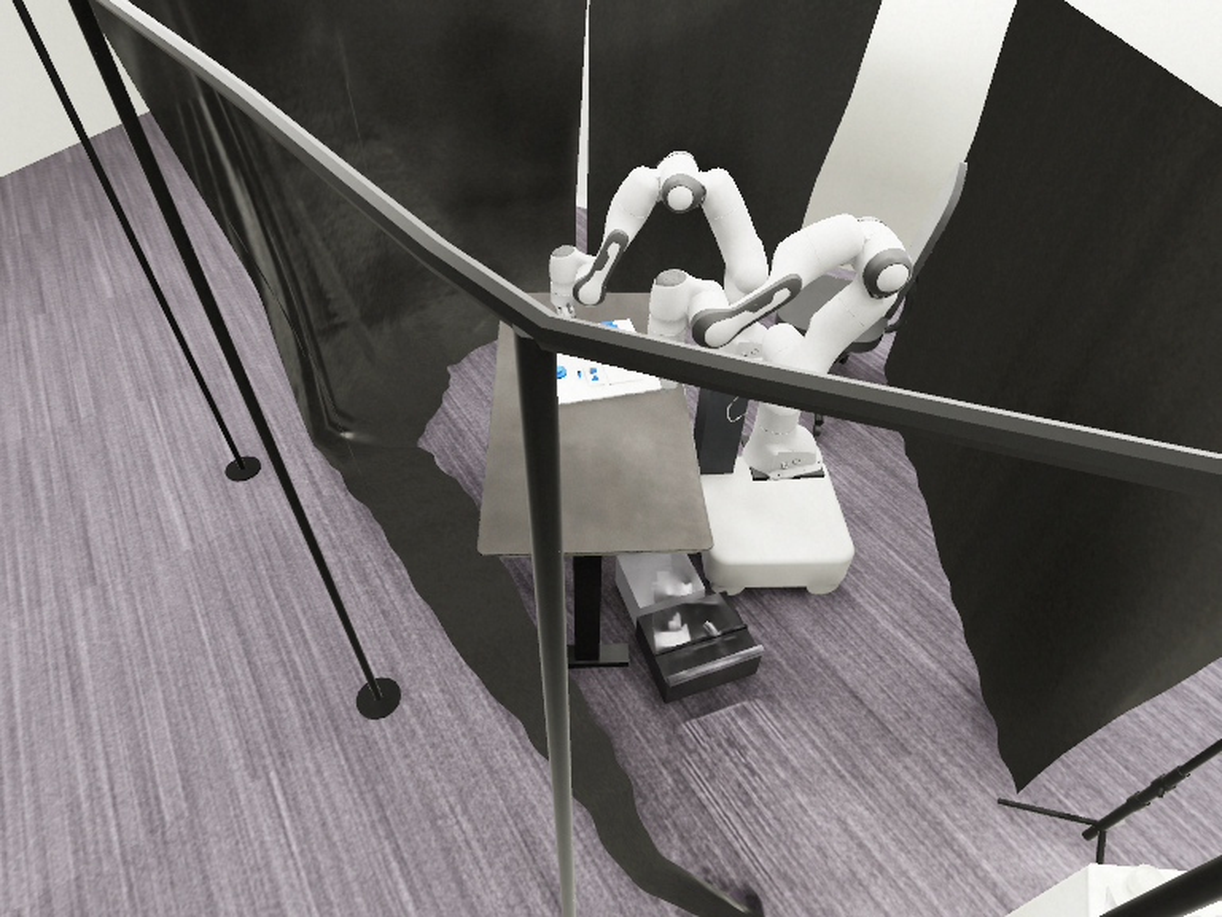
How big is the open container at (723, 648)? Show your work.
Actual span ≈ 35.4 cm
Edge pixels: (646, 662), (747, 628)
Span in the image = √((747 − 646)² + (662 − 628)²) = 107 px
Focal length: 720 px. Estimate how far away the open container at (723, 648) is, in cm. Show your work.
Depth = focal length × actual span ÷ span in the image = 720 × 35.4 ÷ 107 = 238.2 cm
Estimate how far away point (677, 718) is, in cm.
227.5
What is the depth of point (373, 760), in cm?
215.9
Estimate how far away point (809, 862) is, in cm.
199.4
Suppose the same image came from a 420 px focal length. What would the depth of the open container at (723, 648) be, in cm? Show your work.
Depth = focal length × actual span ÷ span in the image = 420 × 35.4 ÷ 107 = 139.0 cm
